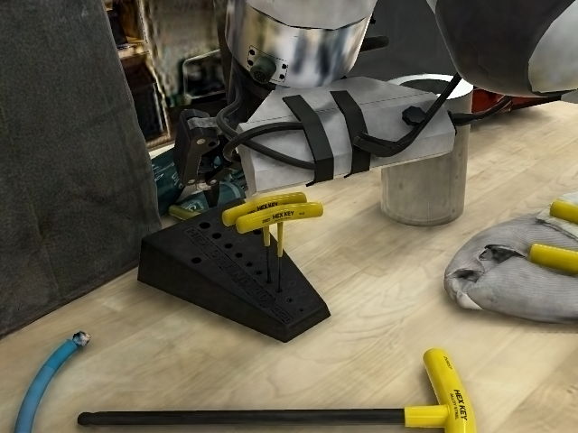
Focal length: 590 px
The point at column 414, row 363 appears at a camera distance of twenty inches.
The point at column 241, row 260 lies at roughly twenty-four inches from the camera.
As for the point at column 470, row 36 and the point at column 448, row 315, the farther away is the point at column 448, row 315.
